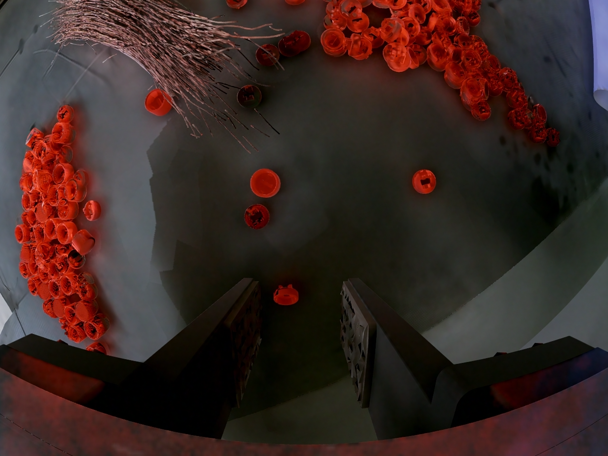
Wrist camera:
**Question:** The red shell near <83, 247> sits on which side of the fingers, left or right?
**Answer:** Left.

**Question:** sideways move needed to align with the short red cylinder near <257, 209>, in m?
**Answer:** 0.023 metres left.

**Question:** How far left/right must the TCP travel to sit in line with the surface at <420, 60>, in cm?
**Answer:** 6.8 centimetres right.

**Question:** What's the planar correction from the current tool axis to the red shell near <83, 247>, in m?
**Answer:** 0.138 metres left and 0.017 metres up.

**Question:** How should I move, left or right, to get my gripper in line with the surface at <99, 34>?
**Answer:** Left.

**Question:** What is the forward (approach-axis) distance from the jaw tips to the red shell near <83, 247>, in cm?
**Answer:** ~4.1 centimetres.

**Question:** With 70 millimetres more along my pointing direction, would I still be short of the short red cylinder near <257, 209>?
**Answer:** No.

